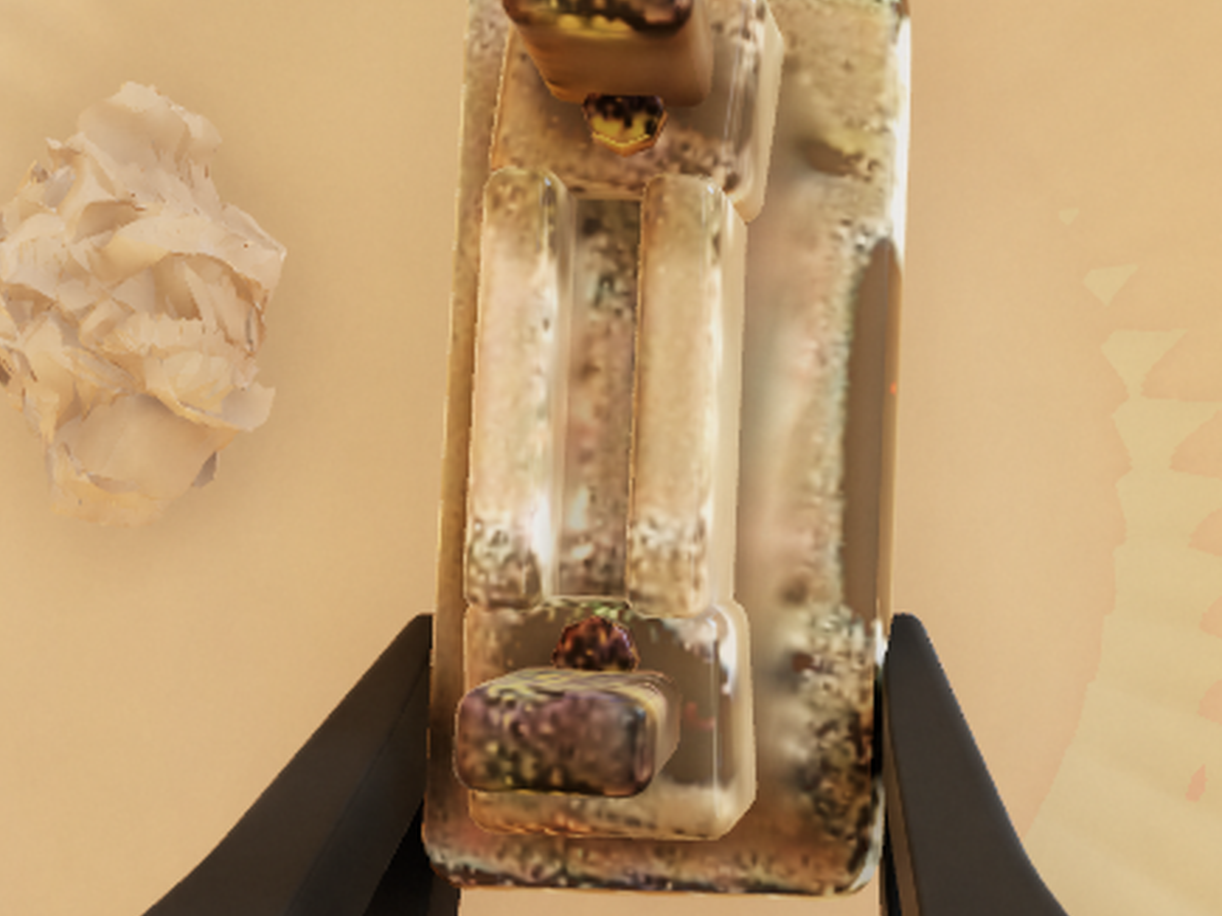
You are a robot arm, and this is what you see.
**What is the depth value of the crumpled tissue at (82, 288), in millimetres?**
In camera coordinates, the crumpled tissue at (82, 288) has a depth of 133 millimetres.

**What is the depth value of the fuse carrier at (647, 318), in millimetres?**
In camera coordinates, the fuse carrier at (647, 318) has a depth of 102 millimetres.

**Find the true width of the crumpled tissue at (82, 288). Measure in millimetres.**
Side to side, the width of the crumpled tissue at (82, 288) is about 29 millimetres.

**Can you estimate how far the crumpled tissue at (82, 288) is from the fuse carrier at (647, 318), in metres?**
Measured point to point, the fuse carrier at (647, 318) and the crumpled tissue at (82, 288) are 0.06 metres apart.

